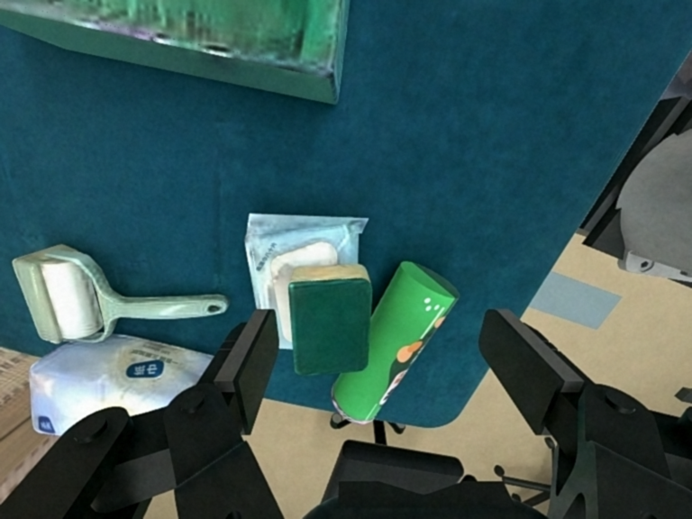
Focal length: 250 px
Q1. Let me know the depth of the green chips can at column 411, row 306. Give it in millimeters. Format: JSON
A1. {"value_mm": 254}

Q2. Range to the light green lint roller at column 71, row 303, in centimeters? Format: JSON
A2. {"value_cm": 28.5}

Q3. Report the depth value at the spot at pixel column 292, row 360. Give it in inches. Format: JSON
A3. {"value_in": 14.4}

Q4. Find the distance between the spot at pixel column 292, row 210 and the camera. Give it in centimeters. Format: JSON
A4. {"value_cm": 28.3}

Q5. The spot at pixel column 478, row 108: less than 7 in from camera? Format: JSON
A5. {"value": false}

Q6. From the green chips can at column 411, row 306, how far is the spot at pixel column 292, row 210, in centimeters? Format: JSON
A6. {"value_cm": 16.4}

